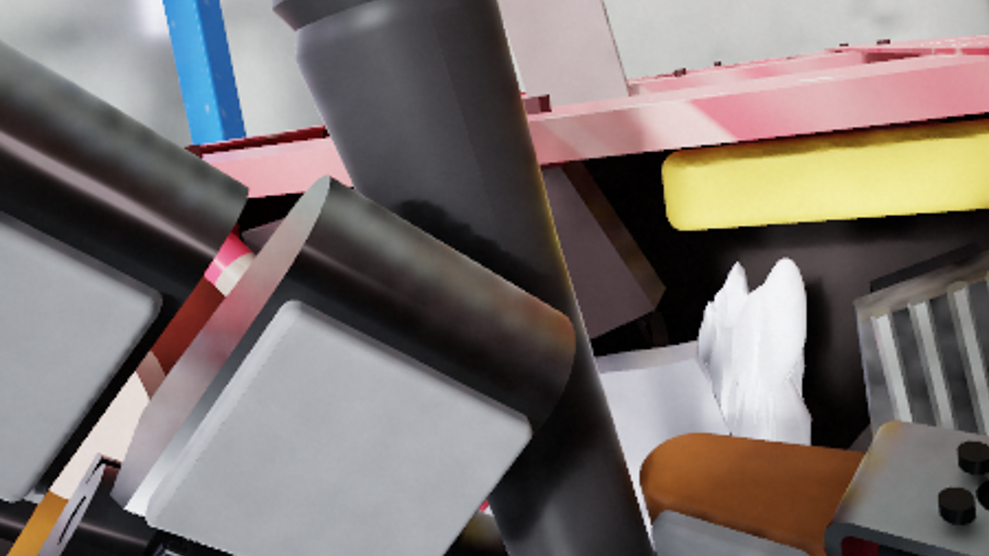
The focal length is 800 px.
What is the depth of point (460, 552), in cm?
11.7
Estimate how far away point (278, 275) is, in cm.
6.8
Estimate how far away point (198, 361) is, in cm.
7.7
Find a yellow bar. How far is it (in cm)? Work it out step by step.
Pixel: (908, 176)
Endpoints: (853, 131), (859, 217)
Size in the image = √((859 − 853)² + (217 − 131)²) = 86 px
Real size ≈ 1.7 cm
Distance from the camera = focal length × real size / size in the image = 800 × 1.7 / 86 = 15.8 cm
